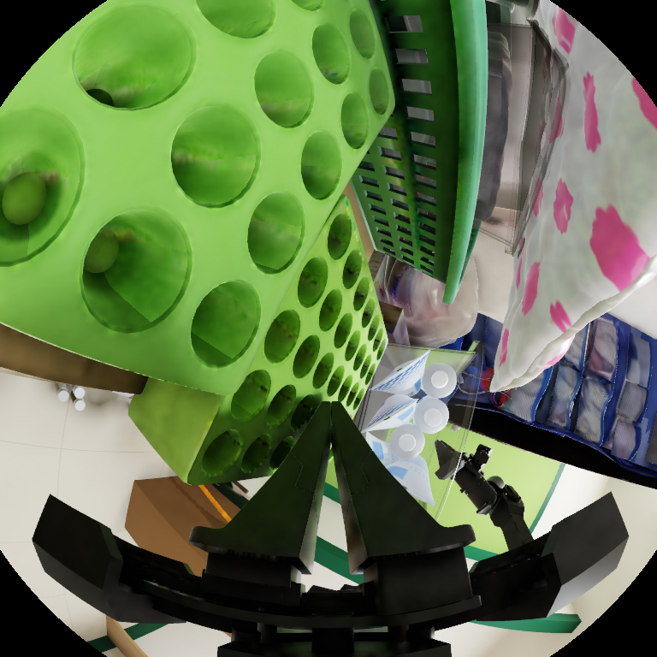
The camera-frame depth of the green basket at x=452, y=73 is 5.0cm.
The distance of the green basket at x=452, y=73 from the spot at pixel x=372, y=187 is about 8.5cm.
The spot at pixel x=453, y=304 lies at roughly 28.4cm from the camera.
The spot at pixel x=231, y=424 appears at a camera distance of 6.7cm.
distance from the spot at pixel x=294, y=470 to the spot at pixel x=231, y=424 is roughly 2.3cm
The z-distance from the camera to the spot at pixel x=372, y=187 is 13.4cm.
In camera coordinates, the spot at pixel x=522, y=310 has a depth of 11.9cm.
